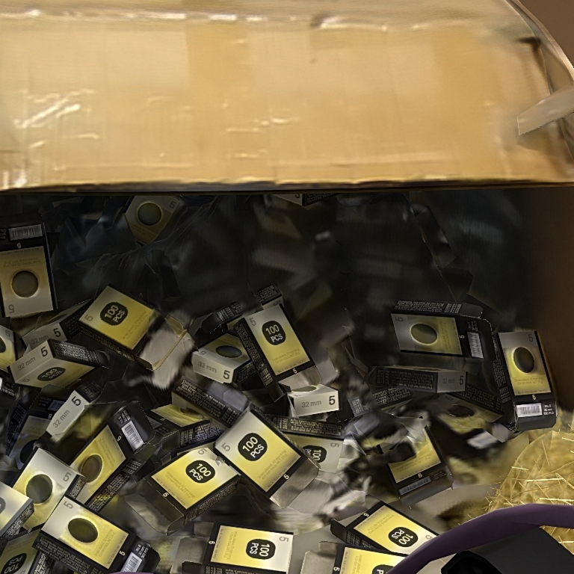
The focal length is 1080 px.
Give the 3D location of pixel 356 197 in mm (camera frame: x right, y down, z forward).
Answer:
(67, -86, 1039)

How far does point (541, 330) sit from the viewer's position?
1028 millimetres

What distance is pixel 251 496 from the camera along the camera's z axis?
3.067 ft

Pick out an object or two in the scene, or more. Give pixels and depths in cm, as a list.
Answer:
- small box [95, 544]: 84.6 cm
- big carton [99, 91]: 89.4 cm

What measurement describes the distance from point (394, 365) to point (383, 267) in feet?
0.302

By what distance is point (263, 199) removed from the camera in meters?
1.035

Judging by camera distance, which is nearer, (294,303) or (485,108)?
(485,108)

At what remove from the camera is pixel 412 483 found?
947mm

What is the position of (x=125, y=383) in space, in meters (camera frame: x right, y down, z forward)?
(-0.146, 0.086, 0.972)

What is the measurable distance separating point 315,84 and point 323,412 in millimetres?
302

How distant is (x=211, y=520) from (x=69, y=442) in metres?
0.142

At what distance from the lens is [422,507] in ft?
3.205

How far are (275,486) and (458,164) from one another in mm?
316

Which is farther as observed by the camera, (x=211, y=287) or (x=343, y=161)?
(x=211, y=287)

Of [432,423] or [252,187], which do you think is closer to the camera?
[252,187]

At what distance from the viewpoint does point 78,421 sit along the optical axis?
37.65 inches

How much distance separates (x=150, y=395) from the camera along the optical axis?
966 mm

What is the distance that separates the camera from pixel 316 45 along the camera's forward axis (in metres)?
0.959
